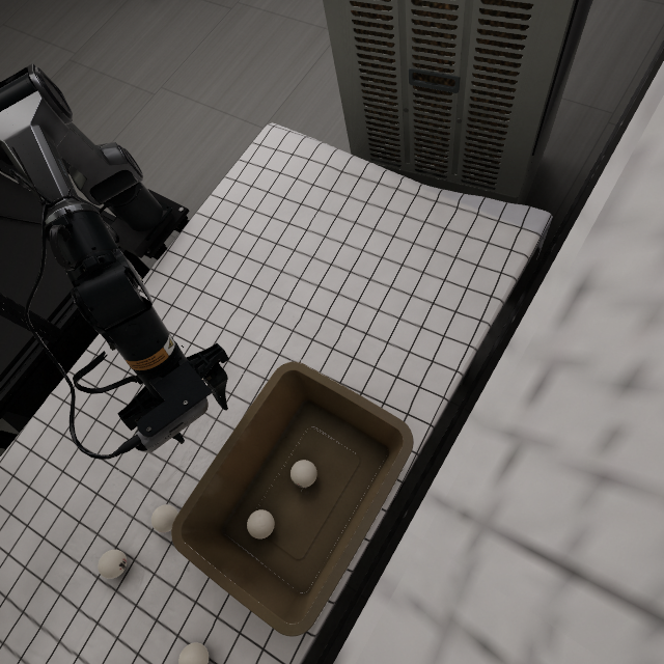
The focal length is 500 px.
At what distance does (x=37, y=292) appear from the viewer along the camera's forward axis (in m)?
1.008

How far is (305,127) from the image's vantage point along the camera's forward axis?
204.3cm

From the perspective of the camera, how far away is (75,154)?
0.724 m

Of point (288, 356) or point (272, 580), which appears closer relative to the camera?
point (272, 580)

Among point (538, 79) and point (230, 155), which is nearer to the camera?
point (538, 79)

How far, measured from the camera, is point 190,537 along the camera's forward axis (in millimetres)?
682

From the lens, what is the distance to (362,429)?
29.96 inches

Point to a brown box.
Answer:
(305, 406)

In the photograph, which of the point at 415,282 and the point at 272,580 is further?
the point at 415,282

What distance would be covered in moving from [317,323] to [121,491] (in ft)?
1.374

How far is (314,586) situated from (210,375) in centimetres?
32.5

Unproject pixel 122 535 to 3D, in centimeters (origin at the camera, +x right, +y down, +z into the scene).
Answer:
(-32.5, 31.7, 77.4)

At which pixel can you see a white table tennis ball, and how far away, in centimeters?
(113,569), 72.4 centimeters

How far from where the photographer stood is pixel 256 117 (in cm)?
210.9

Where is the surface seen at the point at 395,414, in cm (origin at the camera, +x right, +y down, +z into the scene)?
(9.9, 12.8, 77.6)

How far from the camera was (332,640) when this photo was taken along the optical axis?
125.8cm

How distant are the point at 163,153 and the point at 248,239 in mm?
1423

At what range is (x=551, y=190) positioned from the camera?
5.708 feet

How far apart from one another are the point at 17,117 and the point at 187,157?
1.662 m
